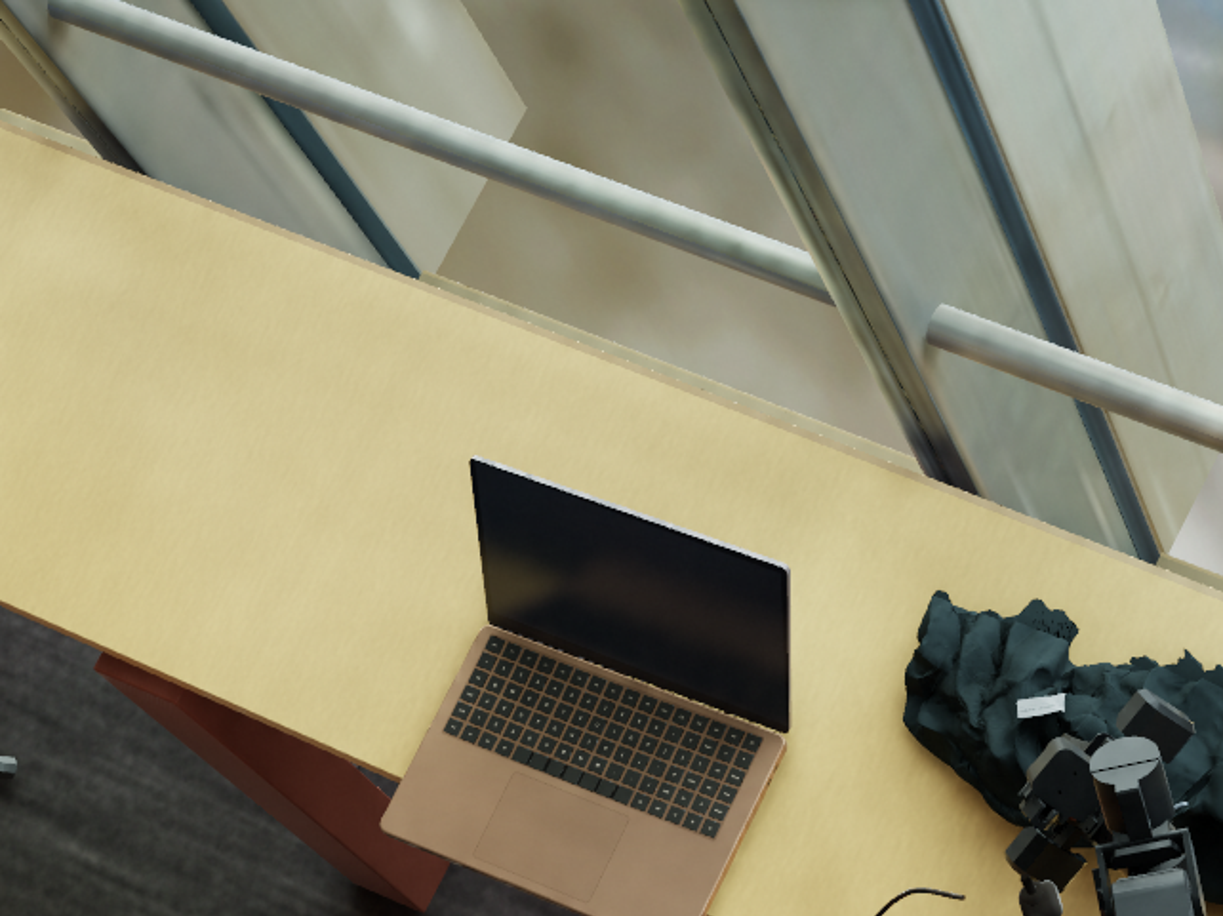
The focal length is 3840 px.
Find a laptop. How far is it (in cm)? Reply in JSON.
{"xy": [505, 762], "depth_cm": 353.0}
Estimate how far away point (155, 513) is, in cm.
373.2
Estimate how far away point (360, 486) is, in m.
3.684
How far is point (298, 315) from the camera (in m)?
3.768
